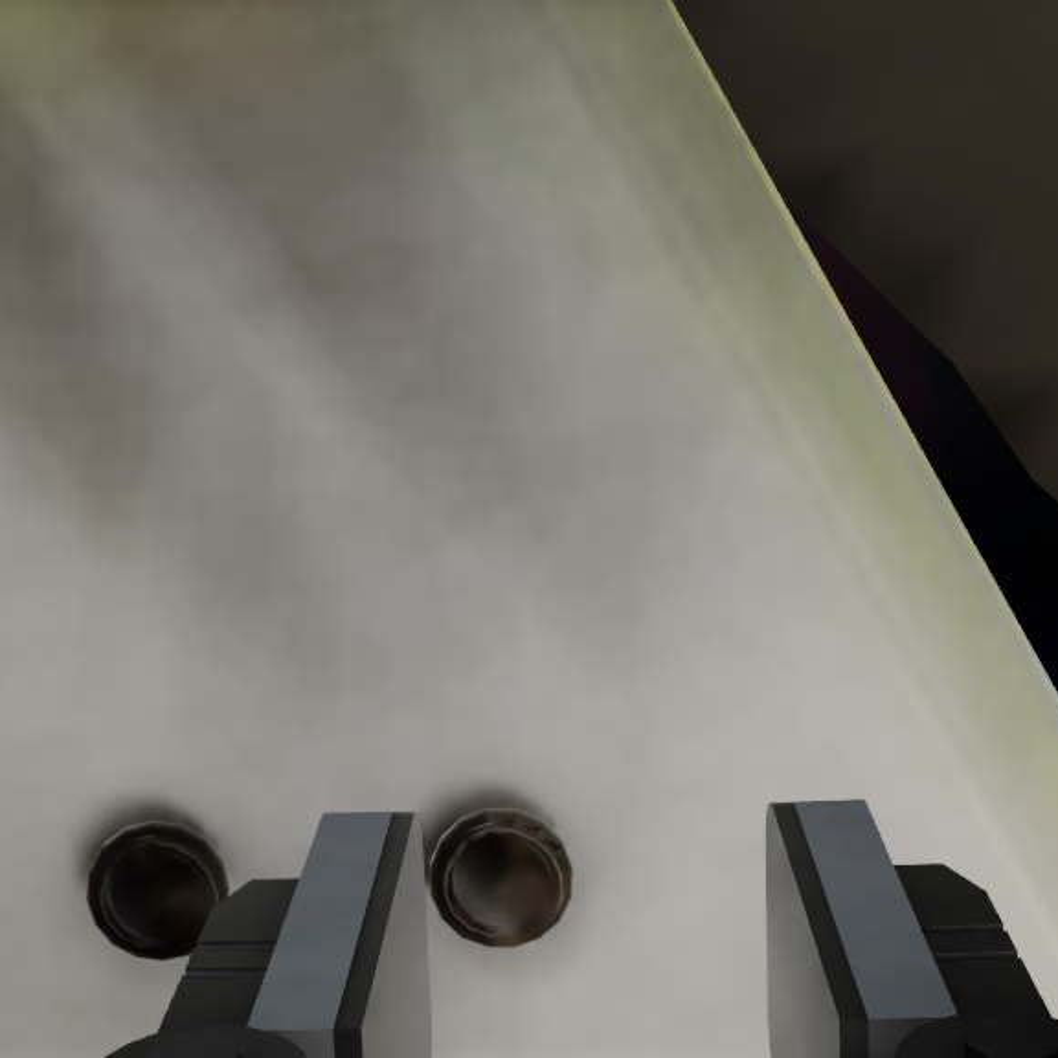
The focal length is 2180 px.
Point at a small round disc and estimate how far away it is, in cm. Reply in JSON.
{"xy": [504, 877], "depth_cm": 21.0}
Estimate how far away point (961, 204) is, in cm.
32.9
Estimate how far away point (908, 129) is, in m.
0.324
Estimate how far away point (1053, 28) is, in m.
0.307
